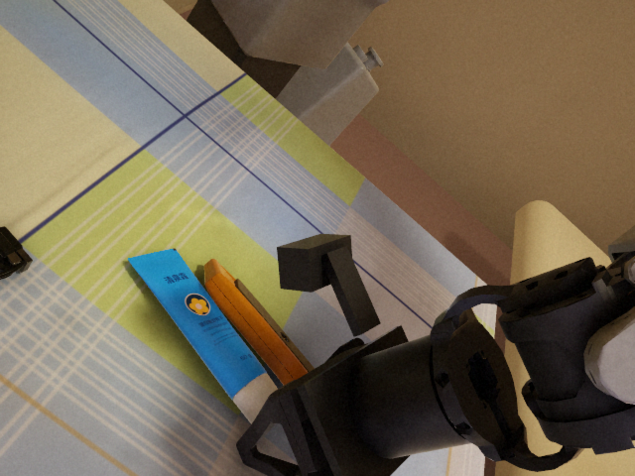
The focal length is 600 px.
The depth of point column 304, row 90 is 100.0 cm.
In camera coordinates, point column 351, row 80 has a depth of 97.7 cm.
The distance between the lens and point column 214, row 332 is 40.3 cm.
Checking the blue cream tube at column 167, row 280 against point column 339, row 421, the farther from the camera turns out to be the blue cream tube at column 167, row 280.
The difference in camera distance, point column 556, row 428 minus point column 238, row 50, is -50.3 cm.
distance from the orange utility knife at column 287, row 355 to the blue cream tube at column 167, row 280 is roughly 9.8 cm
